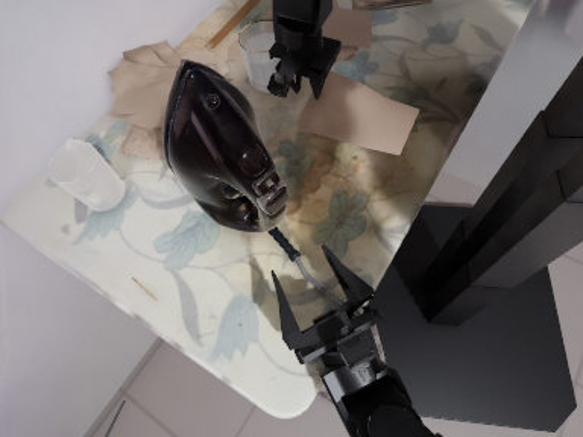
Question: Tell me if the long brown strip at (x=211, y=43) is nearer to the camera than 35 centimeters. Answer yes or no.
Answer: No

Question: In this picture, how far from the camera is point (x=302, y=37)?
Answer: 54 centimeters

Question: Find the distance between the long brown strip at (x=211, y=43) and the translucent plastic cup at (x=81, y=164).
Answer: 38 centimeters

